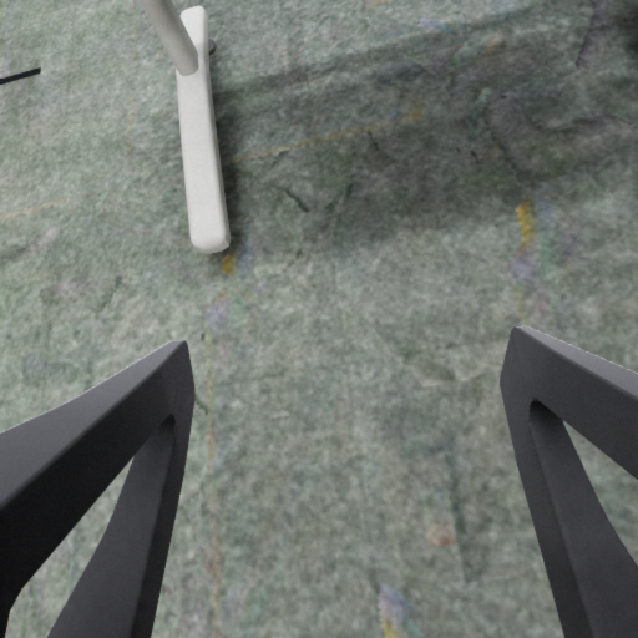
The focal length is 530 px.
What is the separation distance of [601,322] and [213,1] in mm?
972

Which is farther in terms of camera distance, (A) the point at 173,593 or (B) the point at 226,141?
(B) the point at 226,141

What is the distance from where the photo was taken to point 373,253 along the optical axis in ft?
2.717

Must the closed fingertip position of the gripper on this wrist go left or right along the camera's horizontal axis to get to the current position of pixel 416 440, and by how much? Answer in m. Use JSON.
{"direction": "right", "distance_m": 0.127}

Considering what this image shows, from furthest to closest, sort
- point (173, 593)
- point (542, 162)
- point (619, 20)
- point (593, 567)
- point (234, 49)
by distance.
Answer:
point (234, 49), point (619, 20), point (542, 162), point (173, 593), point (593, 567)

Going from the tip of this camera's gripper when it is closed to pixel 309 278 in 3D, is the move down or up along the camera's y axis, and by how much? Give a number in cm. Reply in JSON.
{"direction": "up", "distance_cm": 7.2}

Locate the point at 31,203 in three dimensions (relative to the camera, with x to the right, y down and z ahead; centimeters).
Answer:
(-55.0, -22.1, 101.6)

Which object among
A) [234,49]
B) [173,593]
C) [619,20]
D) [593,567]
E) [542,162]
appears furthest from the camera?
[234,49]

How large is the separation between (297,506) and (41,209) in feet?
2.407

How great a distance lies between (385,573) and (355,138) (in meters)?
0.674

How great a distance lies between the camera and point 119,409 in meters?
0.070

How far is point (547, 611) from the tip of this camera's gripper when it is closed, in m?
0.670

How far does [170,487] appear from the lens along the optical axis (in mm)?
91

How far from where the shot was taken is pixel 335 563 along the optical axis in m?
0.688

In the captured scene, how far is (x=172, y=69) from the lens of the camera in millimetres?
1060

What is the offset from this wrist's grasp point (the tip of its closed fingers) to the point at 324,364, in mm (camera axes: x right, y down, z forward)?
(3, 59, 678)

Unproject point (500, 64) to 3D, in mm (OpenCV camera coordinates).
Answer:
(307, -431, 899)

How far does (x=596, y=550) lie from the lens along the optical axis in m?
0.080

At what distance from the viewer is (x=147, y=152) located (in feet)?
3.276

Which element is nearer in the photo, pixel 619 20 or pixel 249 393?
pixel 249 393

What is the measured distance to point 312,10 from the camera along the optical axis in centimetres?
103.4

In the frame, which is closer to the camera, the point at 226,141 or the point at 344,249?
the point at 344,249

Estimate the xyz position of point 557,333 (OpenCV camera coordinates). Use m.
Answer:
(0.327, 0.020, 0.728)

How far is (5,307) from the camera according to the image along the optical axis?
3.100ft

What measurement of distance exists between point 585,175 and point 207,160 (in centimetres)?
58.6

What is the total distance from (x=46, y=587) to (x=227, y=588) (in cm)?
27.3
